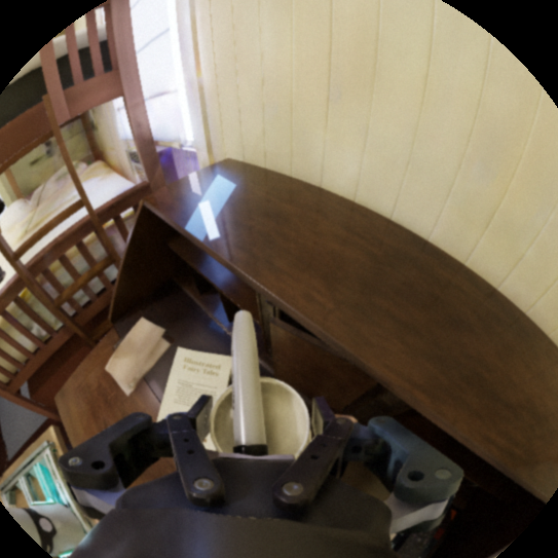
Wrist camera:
From the camera, how far is the marker pen located at <242, 343> (mm)? Tell me briefly.
The marker pen located at <242, 343> appears at a camera distance of 134 millimetres.
From the camera, how far is point <165, 468> (mm)? Tell me briefly.
Point <165, 468> appears at a camera distance of 322 millimetres.
From the camera, how far is point <142, 327> (mm)? Tell me briefly.
Point <142, 327> appears at a camera distance of 515 millimetres.
From the camera, how far is the beige paper located at <132, 364> (mm)? Tell me briefly.
The beige paper located at <132, 364> appears at a camera distance of 453 millimetres.
From the camera, how far is point <205, 248> (mm)? Tell me briefly.
Point <205, 248> appears at a camera distance of 338 millimetres.
From the camera, how far is point <305, 281> (mm)? Tell me briefly.
Point <305, 281> appears at a camera distance of 290 millimetres.
Based on this photo, what's the distance between the marker pen located at <242, 343> and the beige paper located at <132, 364> (mm)? Tell me briefly.
The marker pen located at <242, 343> and the beige paper located at <132, 364> are 482 millimetres apart.
